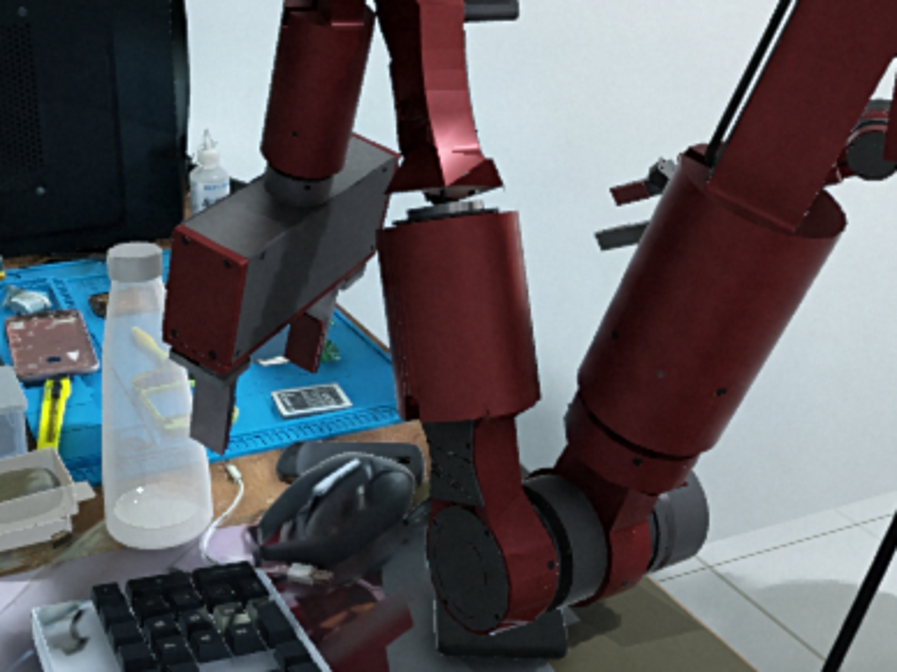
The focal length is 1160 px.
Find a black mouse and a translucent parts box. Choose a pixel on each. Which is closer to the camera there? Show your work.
Black mouse: at (332, 515), depth ≈ 71.1 cm
Translucent parts box: at (1, 422), depth ≈ 81.7 cm
Comparison: 71.1 < 81.7
Answer: black mouse
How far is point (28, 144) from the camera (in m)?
1.182
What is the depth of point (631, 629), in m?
0.651
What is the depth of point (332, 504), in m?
0.717
